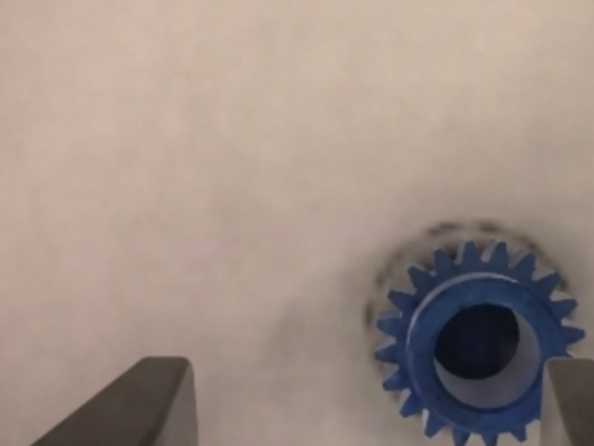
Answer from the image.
1. Give me the depth of the surface at <324, 187>. (Unit: cm) No need to be exact. Return JSON.
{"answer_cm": 15}
2. Give me the depth of the blue gear at <446, 288>. (Unit: cm) No need to be exact. Return JSON.
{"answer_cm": 13}
3. Give me the depth of the surface at <233, 262>. (Unit: cm) No need to be exact. Return JSON.
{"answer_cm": 15}
4. Give me the depth of the surface at <223, 380>. (Unit: cm) No need to be exact. Return JSON.
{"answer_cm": 15}
5. Give me the depth of the surface at <459, 191>. (Unit: cm) No need to be exact. Return JSON.
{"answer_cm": 15}
6. Give me the depth of the surface at <96, 134>. (Unit: cm) No need to be exact. Return JSON.
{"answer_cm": 15}
